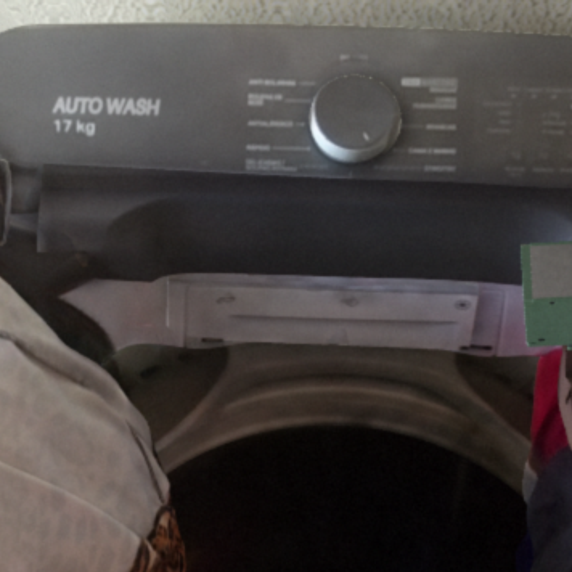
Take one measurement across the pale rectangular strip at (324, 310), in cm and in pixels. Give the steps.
Actual span ≈ 24.7 cm
Opposite edges: (167, 304), (475, 317)
Span in the image = sqrt((475 - 167)^2 + (317 - 304)^2) = 308 px
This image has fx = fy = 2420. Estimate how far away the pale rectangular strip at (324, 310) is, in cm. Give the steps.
Depth = focal length * actual span / span in the image = 2420 * 24.7 / 308 = 194.1 cm
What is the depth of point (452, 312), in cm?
194.4
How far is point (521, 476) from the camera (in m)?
2.06
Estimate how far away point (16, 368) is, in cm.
174.4
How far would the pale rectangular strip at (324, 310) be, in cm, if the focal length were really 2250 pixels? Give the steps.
Depth = focal length * actual span / span in the image = 2250 * 24.7 / 308 = 180.4 cm
